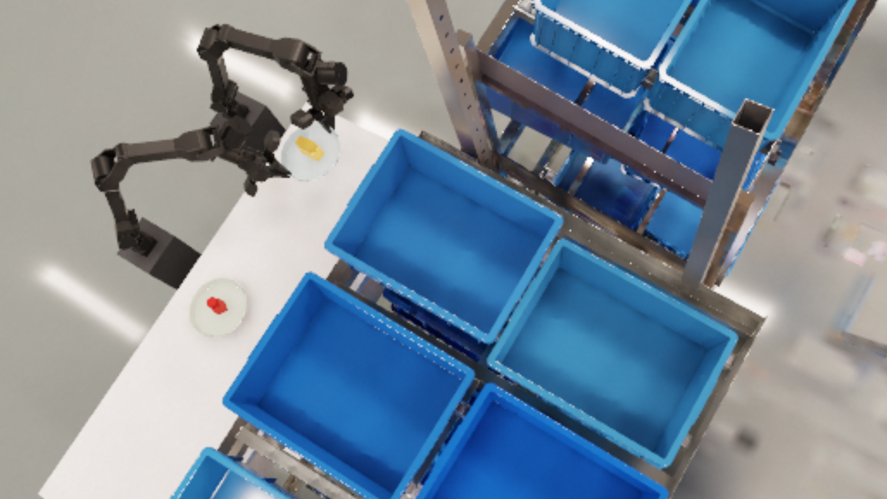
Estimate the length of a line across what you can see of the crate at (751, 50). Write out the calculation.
Real span ≈ 29.5 cm
Edges: (690, 16), (809, 83)
Span in the image = √((809 - 690)² + (83 - 16)²) = 137 px
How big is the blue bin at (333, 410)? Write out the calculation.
Real span ≈ 48.3 cm
Edges: (262, 335), (434, 444)
Span in the image = √((434 - 262)² + (444 - 335)²) = 204 px
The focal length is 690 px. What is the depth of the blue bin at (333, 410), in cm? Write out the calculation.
Distance = focal length · real span / span in the image = 690 · 48.3 / 204 = 163.4 cm
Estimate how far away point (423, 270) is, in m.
1.82
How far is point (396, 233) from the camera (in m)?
1.84
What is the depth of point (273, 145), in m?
1.87
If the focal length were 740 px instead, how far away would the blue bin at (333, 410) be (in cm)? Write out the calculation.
Distance = focal length · real span / span in the image = 740 · 48.3 / 204 = 175.2 cm
